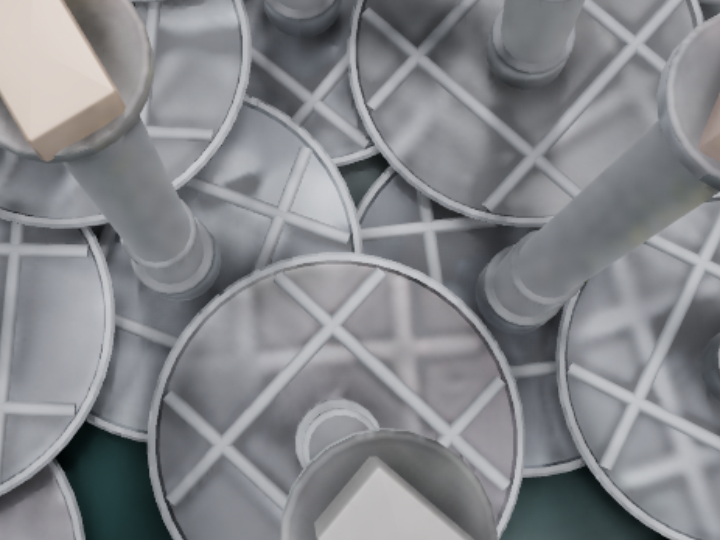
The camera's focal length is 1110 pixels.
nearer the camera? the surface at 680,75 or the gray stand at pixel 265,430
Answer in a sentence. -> In the depth comparison of the surface at 680,75 and the gray stand at pixel 265,430, the closer one is the surface at 680,75.
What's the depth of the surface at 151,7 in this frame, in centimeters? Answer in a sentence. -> Measured from the camera, the surface at 151,7 is 29.9 centimeters away.
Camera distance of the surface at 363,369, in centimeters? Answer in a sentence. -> From where the picture was taken, the surface at 363,369 is about 28.5 centimeters away.
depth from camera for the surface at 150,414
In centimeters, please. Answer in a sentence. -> In camera coordinates, the surface at 150,414 has a depth of 28.0 centimeters.
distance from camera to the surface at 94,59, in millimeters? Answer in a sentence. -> Measured from the camera, the surface at 94,59 is 149 millimeters away.
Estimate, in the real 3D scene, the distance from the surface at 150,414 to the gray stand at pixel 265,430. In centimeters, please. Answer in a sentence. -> From the surface at 150,414 to the gray stand at pixel 265,430 it is 3.0 centimeters.
